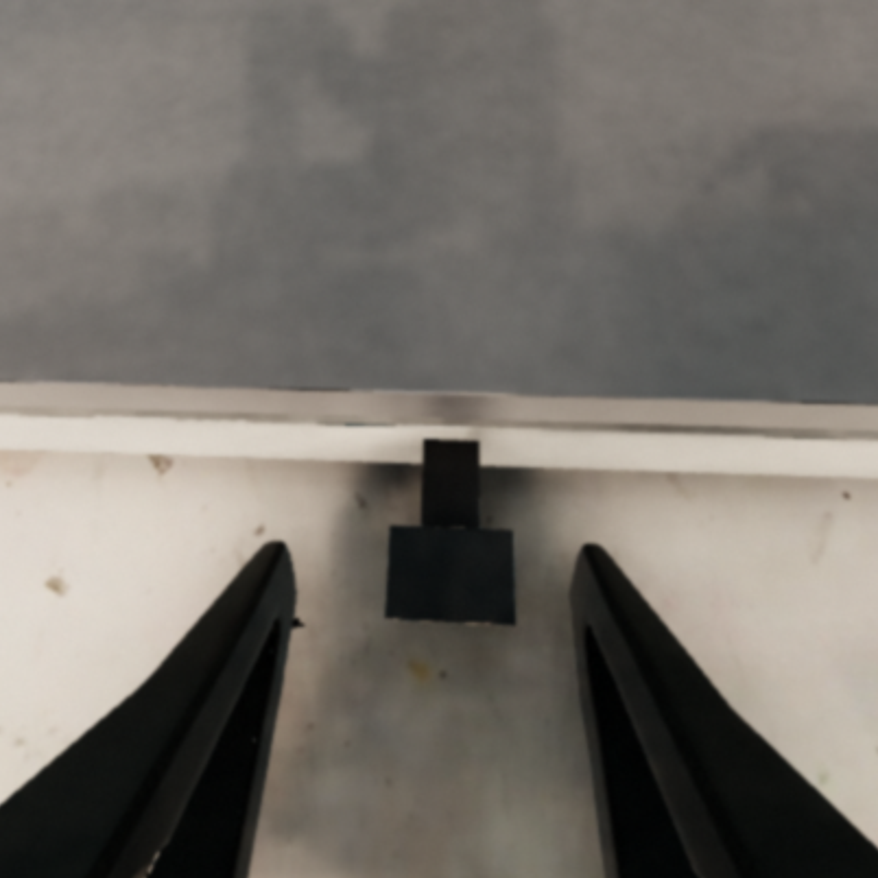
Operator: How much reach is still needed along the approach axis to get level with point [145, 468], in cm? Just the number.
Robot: 2.5
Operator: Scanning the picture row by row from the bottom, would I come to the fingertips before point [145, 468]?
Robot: yes
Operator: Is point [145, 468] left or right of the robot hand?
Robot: left
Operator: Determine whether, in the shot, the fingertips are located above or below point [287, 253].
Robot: below
